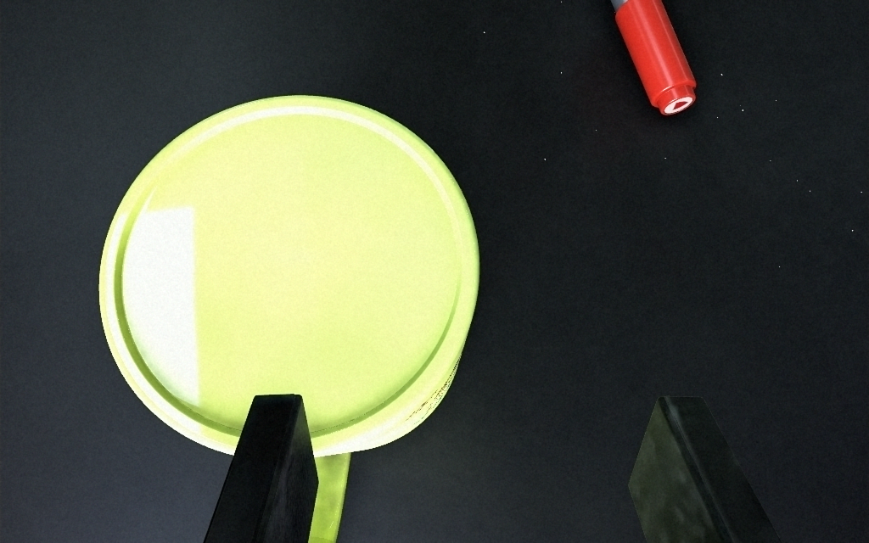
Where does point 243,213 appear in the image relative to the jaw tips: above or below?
In the image, point 243,213 is above the jaw tips.
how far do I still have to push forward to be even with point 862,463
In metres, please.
0.070 m or so.
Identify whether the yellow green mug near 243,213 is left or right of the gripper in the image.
Hmm, left.
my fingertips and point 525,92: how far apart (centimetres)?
18.7 cm in a straight line.
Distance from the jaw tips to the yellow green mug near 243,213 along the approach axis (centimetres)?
About 5.3 cm along the axis.
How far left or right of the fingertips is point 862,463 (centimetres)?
Something like 14.7 cm to the right.
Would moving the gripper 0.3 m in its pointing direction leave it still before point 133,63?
no
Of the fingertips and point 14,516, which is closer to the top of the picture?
The fingertips are closer to the top edge than point 14,516.
